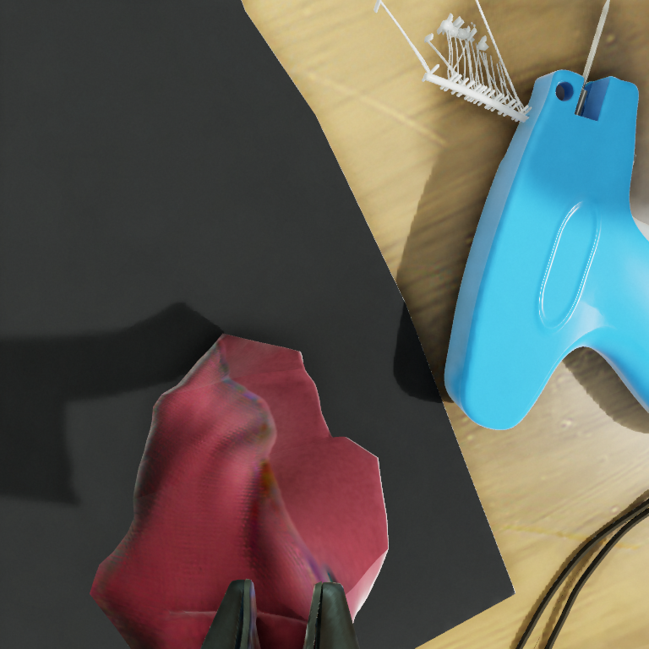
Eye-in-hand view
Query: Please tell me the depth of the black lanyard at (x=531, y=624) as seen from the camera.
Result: about 26.3 cm
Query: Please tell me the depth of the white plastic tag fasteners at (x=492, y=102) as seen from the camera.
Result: about 20.8 cm
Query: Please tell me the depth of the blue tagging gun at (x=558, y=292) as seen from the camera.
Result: about 21.4 cm
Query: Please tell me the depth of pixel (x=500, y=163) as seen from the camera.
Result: about 22.5 cm
